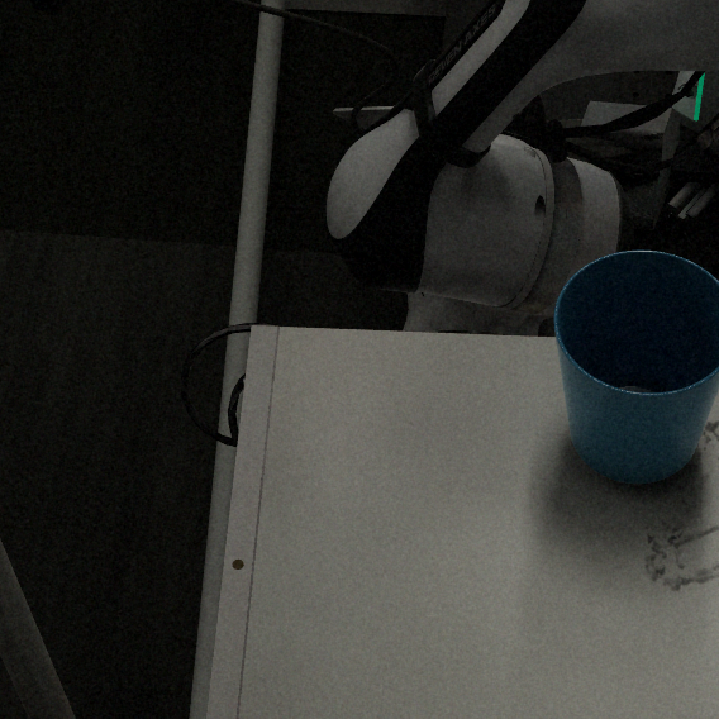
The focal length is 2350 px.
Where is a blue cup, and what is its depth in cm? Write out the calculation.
Pixel: (670, 336)
Endpoints: (590, 466), (672, 254)
Size in the image = √((672 - 590)² + (466 - 254)²) = 227 px
Actual size ≈ 10.0 cm
Depth = focal length × actual size / size in the image = 2350 × 10.0 / 227 = 103.5 cm
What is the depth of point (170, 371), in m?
2.808
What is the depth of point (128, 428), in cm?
275.5
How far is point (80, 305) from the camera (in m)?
2.871
